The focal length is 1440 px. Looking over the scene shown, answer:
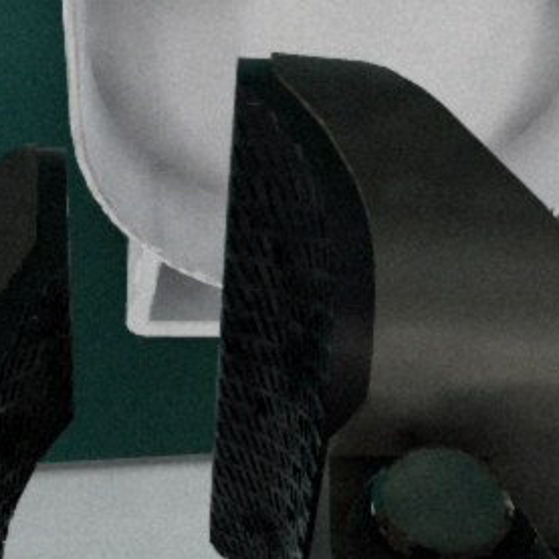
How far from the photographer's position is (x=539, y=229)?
9.0cm

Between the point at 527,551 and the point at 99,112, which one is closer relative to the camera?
the point at 527,551

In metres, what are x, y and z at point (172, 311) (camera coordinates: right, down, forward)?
(-0.014, 0.004, 0.190)

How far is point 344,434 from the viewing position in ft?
0.293

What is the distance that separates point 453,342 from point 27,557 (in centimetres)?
19.5

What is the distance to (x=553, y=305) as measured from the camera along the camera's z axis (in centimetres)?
8.8

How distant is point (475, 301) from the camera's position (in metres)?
0.088

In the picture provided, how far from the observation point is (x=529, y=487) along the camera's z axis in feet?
0.306

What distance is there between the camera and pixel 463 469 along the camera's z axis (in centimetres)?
8.3

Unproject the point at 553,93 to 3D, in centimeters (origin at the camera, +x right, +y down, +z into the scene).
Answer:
(3.4, -2.3, 18.2)

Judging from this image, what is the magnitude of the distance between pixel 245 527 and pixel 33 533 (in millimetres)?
138

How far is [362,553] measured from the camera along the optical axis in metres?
0.082

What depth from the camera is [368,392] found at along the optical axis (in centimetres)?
8.8

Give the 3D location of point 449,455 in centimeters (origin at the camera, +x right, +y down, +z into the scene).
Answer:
(1.0, 1.0, 8.4)

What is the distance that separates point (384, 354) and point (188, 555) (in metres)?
0.189

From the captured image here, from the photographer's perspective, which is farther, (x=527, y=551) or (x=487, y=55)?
(x=487, y=55)

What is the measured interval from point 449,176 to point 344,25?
8.3 centimetres

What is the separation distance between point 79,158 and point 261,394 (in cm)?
5.9

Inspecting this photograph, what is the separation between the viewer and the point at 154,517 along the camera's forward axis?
0.257 meters

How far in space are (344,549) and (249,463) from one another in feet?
0.124
